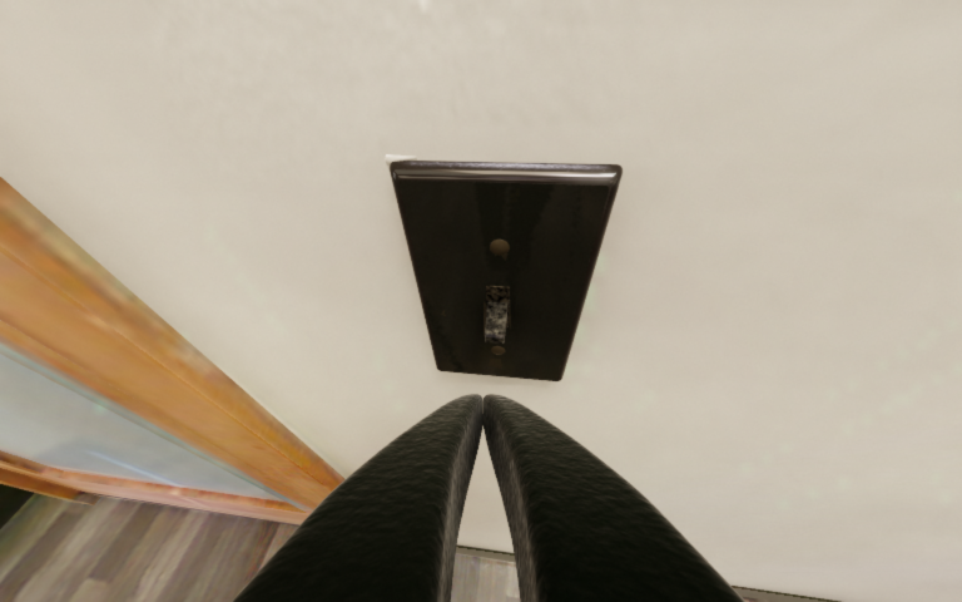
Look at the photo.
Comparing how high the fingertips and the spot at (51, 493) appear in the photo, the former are higher.
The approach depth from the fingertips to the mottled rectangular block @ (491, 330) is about 0.011 meters.
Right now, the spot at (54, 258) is 0.193 meters from the gripper tips.
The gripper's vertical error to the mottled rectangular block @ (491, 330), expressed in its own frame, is 0.029 meters up.
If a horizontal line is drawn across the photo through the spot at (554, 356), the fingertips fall below it.
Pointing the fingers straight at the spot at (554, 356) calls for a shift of 0.033 meters right and 0.014 meters up.
